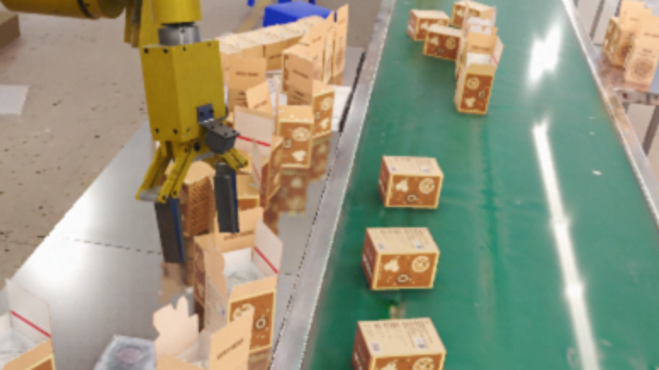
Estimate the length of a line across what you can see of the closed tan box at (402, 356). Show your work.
Actual size: about 13.2 cm
Opposite edges: (351, 359), (446, 354)
Size in pixels = sqrt((446 - 351)^2 + (359 - 354)^2) = 95 px
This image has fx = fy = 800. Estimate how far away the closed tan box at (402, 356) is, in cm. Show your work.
Distance = focal length * actual size / size in pixels = 800 * 13.2 / 95 = 111.2 cm
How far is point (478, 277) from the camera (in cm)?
133.6
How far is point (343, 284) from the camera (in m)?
1.273
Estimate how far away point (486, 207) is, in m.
1.548
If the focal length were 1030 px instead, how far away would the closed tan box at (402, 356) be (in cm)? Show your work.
Distance = focal length * actual size / size in pixels = 1030 * 13.2 / 95 = 143.1 cm
